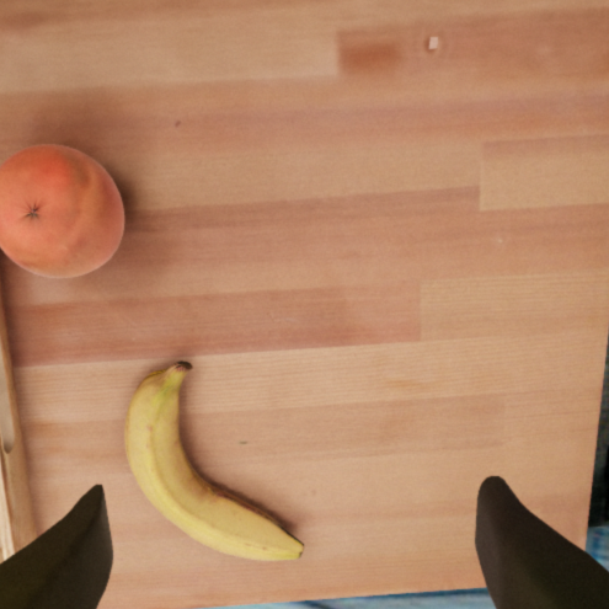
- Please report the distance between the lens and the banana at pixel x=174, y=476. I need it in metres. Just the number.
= 0.401
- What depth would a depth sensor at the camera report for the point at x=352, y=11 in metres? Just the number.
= 0.355
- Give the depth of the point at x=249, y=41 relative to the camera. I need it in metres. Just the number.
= 0.357
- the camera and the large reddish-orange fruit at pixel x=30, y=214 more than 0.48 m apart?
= no
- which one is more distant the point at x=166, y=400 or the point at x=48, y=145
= point at x=166, y=400
